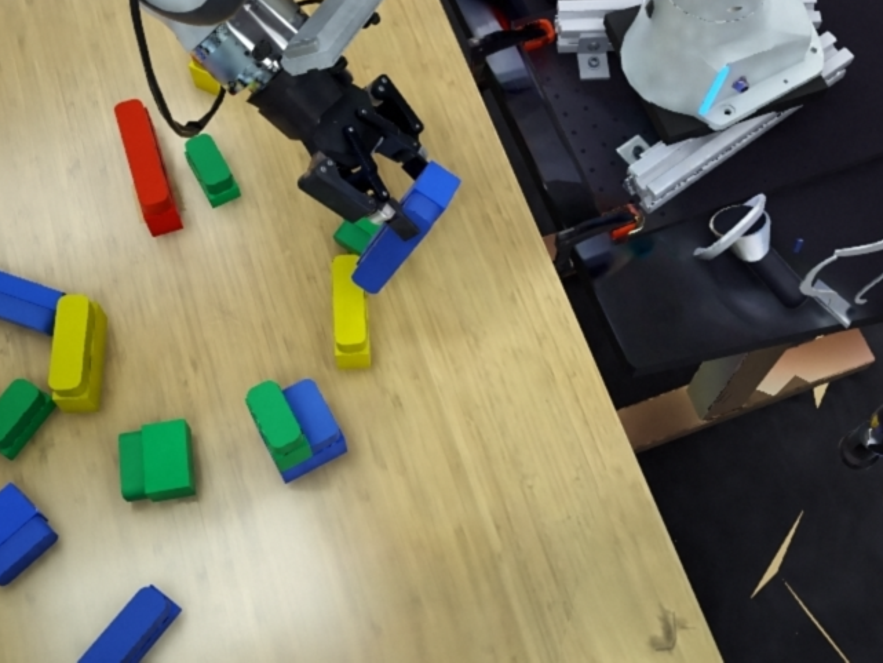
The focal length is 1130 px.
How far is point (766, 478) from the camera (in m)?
1.84
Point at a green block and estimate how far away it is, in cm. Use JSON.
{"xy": [267, 399], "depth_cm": 95.8}
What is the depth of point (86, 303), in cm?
102.4
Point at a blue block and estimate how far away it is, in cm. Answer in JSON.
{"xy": [6, 536], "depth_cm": 95.6}
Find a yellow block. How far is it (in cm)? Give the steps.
Location: (70, 332)
Edge pixels: (72, 413), (83, 295)
Size in pixels = √((83 − 72)² + (413 − 295)²) = 119 px
Physical size ≈ 10.9 cm
Depth = focal length × physical size ÷ size in pixels = 1130 × 10.9 ÷ 119 = 103.5 cm
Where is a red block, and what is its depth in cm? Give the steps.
Location: (134, 121)
Edge pixels: (128, 100), (166, 233)
Size in pixels = √((166 − 128)² + (233 − 100)²) = 138 px
Physical size ≈ 13.7 cm
Depth = focal length × physical size ÷ size in pixels = 1130 × 13.7 ÷ 138 = 112.2 cm
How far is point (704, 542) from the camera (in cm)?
178.8
